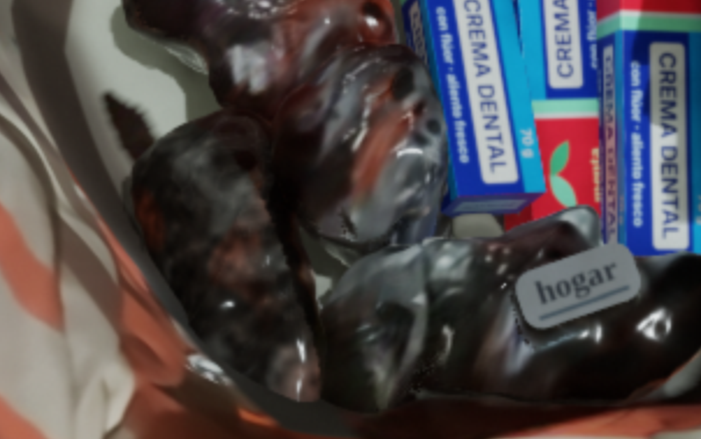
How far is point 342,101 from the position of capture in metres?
0.684

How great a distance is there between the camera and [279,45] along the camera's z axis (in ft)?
2.337

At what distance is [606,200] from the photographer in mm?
697

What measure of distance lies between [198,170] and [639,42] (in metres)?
0.177

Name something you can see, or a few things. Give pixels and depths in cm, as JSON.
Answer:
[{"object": "toothpaste carton", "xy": [630, 31], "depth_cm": 68.2}]

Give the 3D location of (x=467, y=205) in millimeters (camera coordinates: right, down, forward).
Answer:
(45, -5, 687)

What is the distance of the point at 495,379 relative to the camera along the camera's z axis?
25.94 inches

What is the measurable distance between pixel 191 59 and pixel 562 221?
0.624ft

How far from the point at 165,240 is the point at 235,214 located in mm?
31

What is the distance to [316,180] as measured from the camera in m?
0.682

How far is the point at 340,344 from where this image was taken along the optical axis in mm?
670

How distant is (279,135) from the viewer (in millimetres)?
696

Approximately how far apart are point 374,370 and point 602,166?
12.4 cm

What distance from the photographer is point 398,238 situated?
2.256 ft

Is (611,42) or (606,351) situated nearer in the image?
(606,351)

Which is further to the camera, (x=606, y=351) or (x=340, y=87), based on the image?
(x=340, y=87)

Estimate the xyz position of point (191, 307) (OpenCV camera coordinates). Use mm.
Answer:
(-59, 33, 683)
